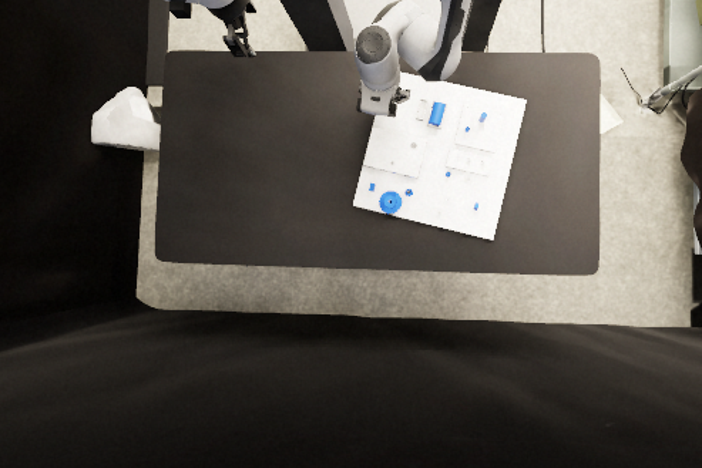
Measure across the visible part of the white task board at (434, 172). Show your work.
True span: about 38.5 cm
Edge pixels: (422, 223), (456, 84)
Apparent span = sqrt((456 - 422)^2 + (223 - 84)^2) = 143 px
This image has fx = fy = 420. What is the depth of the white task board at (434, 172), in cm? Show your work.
Depth = focal length * true span / apparent span = 420 * 38.5 / 143 = 113.1 cm
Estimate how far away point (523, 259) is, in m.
1.116
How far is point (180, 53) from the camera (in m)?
1.198
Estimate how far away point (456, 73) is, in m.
1.151
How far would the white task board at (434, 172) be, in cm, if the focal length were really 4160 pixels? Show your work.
Depth = focal length * true span / apparent span = 4160 * 38.5 / 143 = 1120.0 cm
